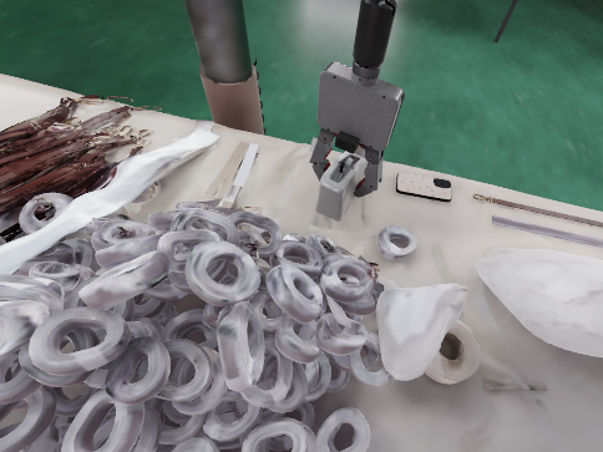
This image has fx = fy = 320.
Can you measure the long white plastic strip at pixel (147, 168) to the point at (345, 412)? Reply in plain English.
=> The real-world distance between the long white plastic strip at pixel (147, 168) and the point at (345, 412) is approximately 65.7cm.
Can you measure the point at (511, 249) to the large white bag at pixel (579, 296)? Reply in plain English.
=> The real-world distance between the point at (511, 249) and the large white bag at pixel (579, 296) is approximately 23.2cm.
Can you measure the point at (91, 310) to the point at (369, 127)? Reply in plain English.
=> The real-world distance between the point at (91, 310) and the point at (369, 127) is approximately 49.0cm.
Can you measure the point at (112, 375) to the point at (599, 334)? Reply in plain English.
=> The real-world distance between the point at (112, 375) and the point at (599, 334) is approximately 69.2cm.
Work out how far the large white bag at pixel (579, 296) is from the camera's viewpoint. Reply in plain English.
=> As far as I can tell, the large white bag at pixel (579, 296) is 47.6cm from the camera.
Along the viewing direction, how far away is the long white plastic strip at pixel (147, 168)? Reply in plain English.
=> Looking through the camera, the long white plastic strip at pixel (147, 168) is about 79.1cm away.
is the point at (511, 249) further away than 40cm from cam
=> Yes.
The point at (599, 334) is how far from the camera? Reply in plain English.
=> The point at (599, 334) is at a depth of 40.9cm.
